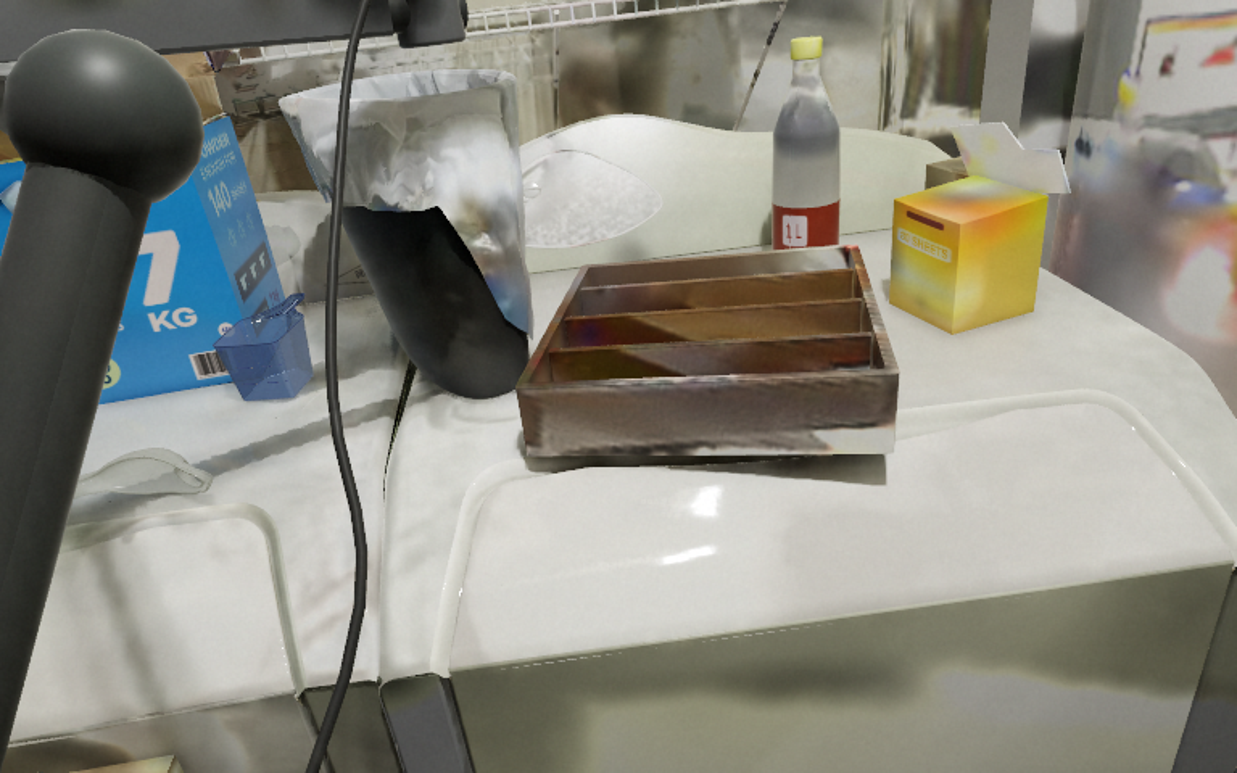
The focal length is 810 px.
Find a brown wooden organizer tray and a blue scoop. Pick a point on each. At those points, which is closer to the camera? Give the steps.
Brown wooden organizer tray: at (582, 390), depth ≈ 60.2 cm
Blue scoop: at (284, 361), depth ≈ 75.6 cm
Comparison: 60.2 < 75.6
Closer to the camera: brown wooden organizer tray
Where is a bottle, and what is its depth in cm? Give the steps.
Pixel: (802, 147)
Opposite edges: (773, 144), (840, 144)
Size in the image = 840 − 773 = 67 px
Real size ≈ 6.9 cm
Depth = focal length × real size ÷ size in the image = 810 × 6.9 ÷ 67 = 83.4 cm
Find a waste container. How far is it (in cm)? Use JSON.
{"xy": [435, 239], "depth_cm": 66.9}
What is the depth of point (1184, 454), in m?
0.626
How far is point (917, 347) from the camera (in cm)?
73.8
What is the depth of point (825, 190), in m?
0.861
